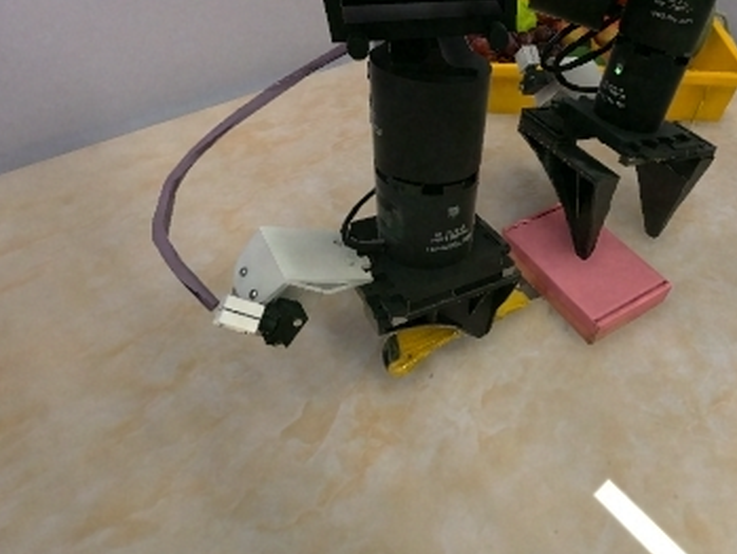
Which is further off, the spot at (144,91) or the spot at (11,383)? The spot at (144,91)
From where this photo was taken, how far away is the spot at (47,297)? Approx. 0.47 m
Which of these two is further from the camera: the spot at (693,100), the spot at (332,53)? The spot at (693,100)
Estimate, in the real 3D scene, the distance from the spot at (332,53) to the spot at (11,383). Approx. 0.33 m
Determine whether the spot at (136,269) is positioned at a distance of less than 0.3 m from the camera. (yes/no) No
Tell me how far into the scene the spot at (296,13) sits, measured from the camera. Approx. 0.67 m
